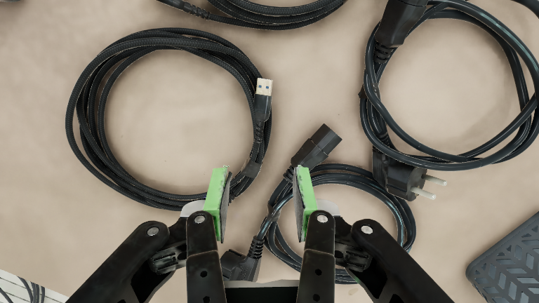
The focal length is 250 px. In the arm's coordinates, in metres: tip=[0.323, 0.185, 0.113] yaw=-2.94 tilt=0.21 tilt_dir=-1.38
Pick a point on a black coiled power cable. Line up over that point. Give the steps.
Black coiled power cable: at (323, 136)
Where the gripper would land: (261, 146)
Gap right in the image ≈ 0.054 m
Gap up in the image ≈ 0.009 m
Image right, in the arm's axes = (cos(yaw), sin(yaw)) = (cos(-2.94), sin(-2.94)) = (-0.980, -0.200)
Image up, in the arm's axes = (-sin(yaw), cos(yaw)) = (0.200, -0.980)
Move = gap right × image right + gap up × image up = 0.054 × (-0.980, -0.200) + 0.009 × (0.200, -0.980) = (-0.051, -0.020) m
Target = tip + move = (0.323, 0.185) + (-0.051, -0.020) = (0.272, 0.165) m
Distance to move = √((-0.051)² + (-0.020)²) = 0.055 m
Already lined up (within 0.02 m)? 0.055 ≥ 0.02, so no
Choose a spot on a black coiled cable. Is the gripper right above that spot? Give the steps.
Black coiled cable: at (256, 21)
Where the gripper would land: (261, 146)
Gap right in the image ≈ -0.003 m
Gap up in the image ≈ 0.099 m
Image right, in the arm's axes = (cos(yaw), sin(yaw)) = (cos(-2.94), sin(-2.94)) = (-0.980, -0.200)
Image up, in the arm's axes = (-sin(yaw), cos(yaw)) = (0.200, -0.980)
Move = gap right × image right + gap up × image up = -0.003 × (-0.980, -0.200) + 0.099 × (0.200, -0.980) = (0.023, -0.096) m
Target = tip + move = (0.323, 0.185) + (0.023, -0.096) = (0.346, 0.089) m
Distance to move = √(0.023² + (-0.096)²) = 0.099 m
Lined up (within 0.02 m)? 0.099 ≥ 0.02, so no
